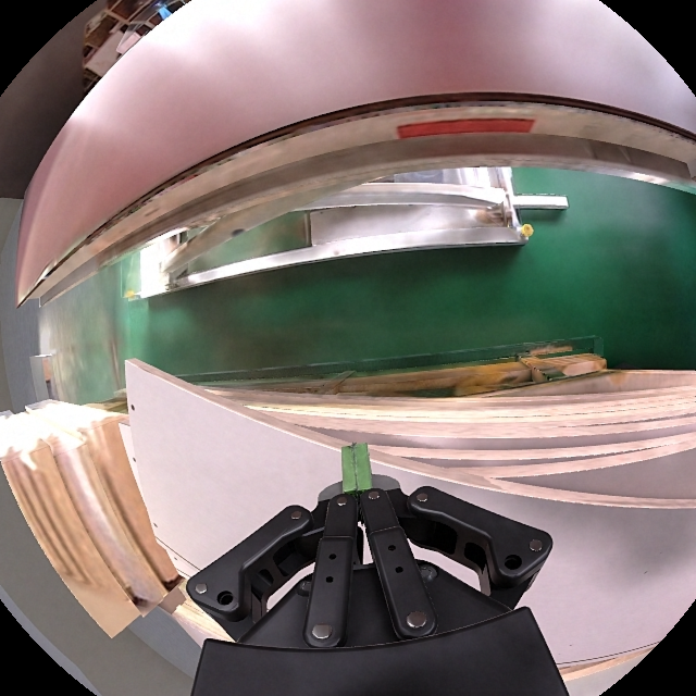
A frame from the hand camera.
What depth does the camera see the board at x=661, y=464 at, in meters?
Approx. 0.148 m.

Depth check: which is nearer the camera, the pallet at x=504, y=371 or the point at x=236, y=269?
The pallet at x=504, y=371.

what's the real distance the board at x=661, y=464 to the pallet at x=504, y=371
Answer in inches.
Approx. 22.9 in.

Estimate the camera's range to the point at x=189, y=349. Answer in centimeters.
Approx. 148.0 cm.

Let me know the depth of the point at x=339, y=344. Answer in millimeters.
Approx. 1200 mm.

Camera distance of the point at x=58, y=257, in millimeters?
Approx. 477 mm.

